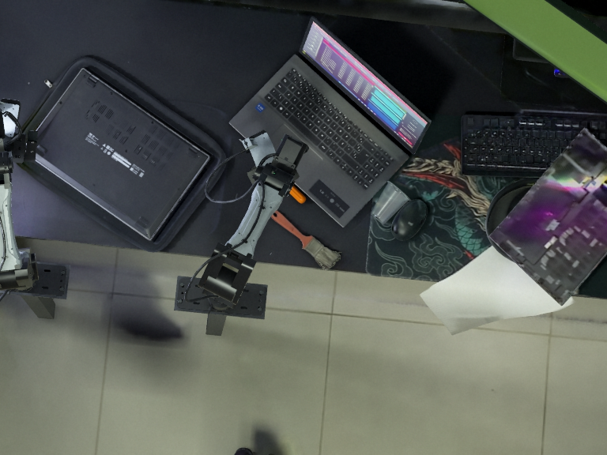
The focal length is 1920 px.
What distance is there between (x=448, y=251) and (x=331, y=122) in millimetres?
408

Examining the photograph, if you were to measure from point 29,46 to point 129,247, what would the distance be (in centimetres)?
53.1

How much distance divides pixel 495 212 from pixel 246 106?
0.631 m

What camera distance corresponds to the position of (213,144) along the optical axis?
447.3cm

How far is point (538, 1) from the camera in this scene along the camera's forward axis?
411.3cm

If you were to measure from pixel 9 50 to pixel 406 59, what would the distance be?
0.936 m

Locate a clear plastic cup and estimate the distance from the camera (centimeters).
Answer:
(388, 204), 443.5 centimeters

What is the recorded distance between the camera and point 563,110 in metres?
4.550

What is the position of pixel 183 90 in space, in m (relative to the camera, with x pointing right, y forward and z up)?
(-0.281, 4.499, 0.322)

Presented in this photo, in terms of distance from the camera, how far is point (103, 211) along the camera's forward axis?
14.570ft

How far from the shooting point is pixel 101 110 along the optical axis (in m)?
4.450

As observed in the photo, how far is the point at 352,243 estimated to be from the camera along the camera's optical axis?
4.474 m

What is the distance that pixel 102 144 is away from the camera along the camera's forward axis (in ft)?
14.567

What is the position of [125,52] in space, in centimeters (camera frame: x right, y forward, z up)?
(-41.9, 450.3, 41.2)

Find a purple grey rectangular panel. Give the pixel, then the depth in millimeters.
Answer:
[604,203], 4460 millimeters

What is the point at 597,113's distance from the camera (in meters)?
4.554
